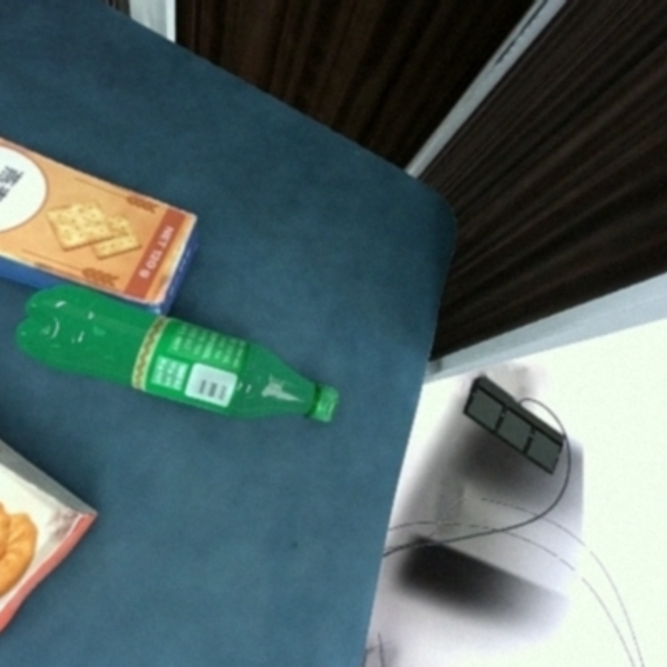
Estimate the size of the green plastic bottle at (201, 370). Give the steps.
True span ≈ 21.6 cm
Edges: (26, 314), (316, 408)
Span in pixels = √((316 - 26)² + (408 - 314)²) = 305 px
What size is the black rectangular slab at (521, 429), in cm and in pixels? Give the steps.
True span ≈ 40.4 cm
Edges: (470, 393), (559, 456)
Span in pixels = √((559 - 470)² + (456 - 393)²) = 109 px
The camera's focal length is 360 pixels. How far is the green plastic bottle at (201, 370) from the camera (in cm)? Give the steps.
Distance from the camera = focal length · true span / span in pixels = 360 · 21.6 / 305 = 25.5 cm
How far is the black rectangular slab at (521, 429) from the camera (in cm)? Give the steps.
Distance from the camera = focal length · true span / span in pixels = 360 · 40.4 / 109 = 133.4 cm
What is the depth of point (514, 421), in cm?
129.1
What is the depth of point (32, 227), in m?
0.27
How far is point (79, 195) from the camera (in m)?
0.29
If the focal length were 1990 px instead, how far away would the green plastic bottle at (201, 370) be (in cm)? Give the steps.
Distance from the camera = focal length · true span / span in pixels = 1990 · 21.6 / 305 = 140.9 cm
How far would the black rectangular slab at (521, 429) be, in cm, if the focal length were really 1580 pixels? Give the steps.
Distance from the camera = focal length · true span / span in pixels = 1580 · 40.4 / 109 = 585.6 cm
